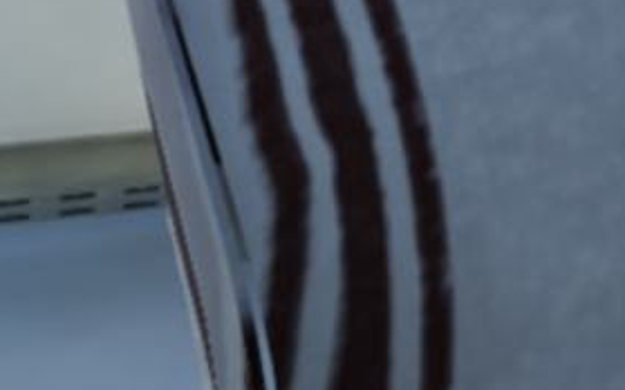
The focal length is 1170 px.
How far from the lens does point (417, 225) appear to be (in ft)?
0.395

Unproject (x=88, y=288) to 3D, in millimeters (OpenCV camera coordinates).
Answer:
(-111, 47, 578)

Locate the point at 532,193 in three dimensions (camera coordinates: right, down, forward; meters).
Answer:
(0.021, 0.000, 0.119)

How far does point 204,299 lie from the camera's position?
13.7 cm

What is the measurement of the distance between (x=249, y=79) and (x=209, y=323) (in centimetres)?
2.9

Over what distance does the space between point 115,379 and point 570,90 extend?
17.65 inches

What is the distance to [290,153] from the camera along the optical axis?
128 mm

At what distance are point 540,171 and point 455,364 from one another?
0.84 inches

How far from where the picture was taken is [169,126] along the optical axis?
14.6 cm

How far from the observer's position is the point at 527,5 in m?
0.129

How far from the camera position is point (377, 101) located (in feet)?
0.421

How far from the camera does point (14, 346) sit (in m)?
0.546

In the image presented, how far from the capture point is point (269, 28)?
0.136 metres

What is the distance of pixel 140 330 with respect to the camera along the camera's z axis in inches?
22.30

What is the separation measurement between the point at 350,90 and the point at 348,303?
0.025m

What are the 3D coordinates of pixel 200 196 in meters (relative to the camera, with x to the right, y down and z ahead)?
(-0.013, 0.000, 0.137)

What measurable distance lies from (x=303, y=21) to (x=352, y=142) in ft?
0.058
